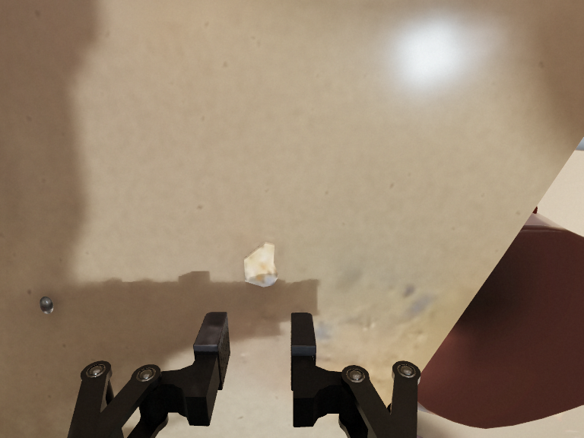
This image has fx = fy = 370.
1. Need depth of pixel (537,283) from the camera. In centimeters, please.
52.3 centimeters
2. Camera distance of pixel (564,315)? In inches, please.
21.3 inches
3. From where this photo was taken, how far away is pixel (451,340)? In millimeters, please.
557 millimeters
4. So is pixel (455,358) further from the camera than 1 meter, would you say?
no
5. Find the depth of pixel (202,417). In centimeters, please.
10.1 centimeters
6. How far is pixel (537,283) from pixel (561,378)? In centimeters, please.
18.6 centimeters
